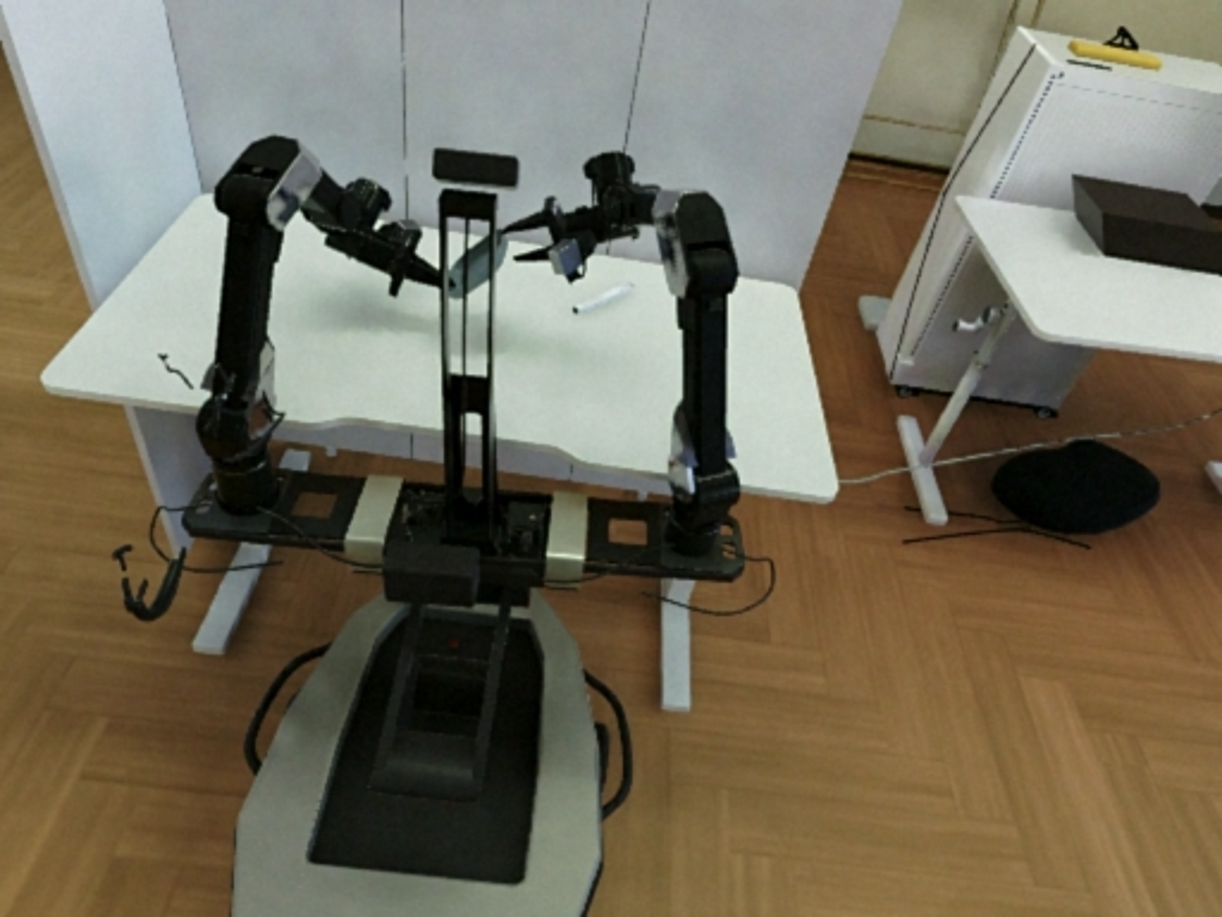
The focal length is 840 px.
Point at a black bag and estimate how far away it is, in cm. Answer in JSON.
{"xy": [1051, 488], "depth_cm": 227.3}
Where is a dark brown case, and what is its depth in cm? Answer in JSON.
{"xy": [1113, 216], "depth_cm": 191.1}
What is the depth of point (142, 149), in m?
1.40
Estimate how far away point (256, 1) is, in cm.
139.2
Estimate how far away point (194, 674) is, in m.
1.65
